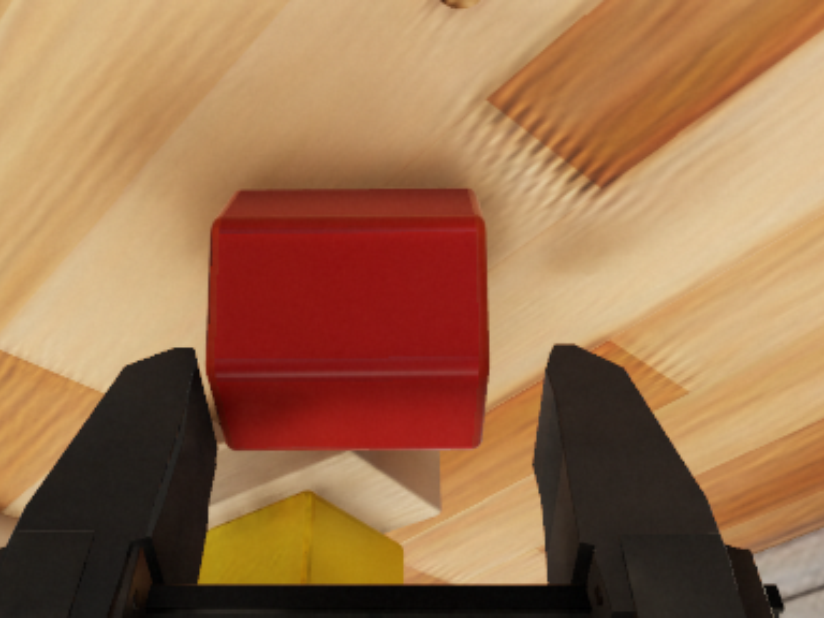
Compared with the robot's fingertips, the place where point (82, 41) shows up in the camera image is higher.
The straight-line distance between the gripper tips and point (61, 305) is 2.8in.
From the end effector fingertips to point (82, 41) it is 2.7in.
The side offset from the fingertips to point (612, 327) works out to 1.8in right.
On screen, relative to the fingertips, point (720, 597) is lower.
